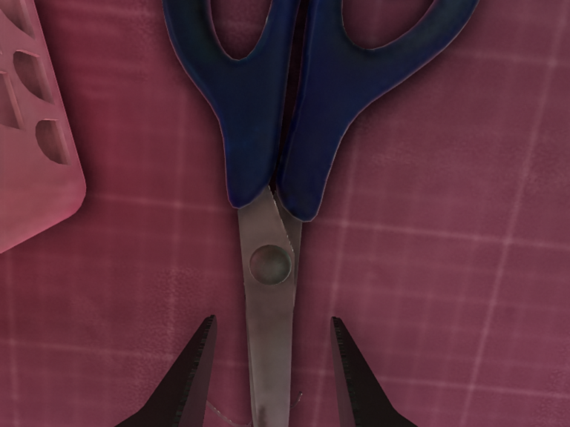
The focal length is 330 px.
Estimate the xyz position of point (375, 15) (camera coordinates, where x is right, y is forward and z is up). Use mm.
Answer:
(24, 89, 53)

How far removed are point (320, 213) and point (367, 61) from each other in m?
0.042

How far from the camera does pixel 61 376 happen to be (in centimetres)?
10.9

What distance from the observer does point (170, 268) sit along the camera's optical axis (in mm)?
102

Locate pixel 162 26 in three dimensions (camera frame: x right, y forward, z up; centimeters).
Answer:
(-3.3, 8.9, 5.1)

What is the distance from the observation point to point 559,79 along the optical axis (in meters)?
0.092

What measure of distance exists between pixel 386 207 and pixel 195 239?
58mm

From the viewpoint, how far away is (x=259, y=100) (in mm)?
80

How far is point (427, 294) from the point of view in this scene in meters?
0.104

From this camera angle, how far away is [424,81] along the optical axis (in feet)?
0.301

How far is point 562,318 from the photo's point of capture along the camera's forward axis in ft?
0.347

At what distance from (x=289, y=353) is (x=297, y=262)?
0.091 feet

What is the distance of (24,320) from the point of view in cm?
10.5

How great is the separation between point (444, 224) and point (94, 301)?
0.111 m
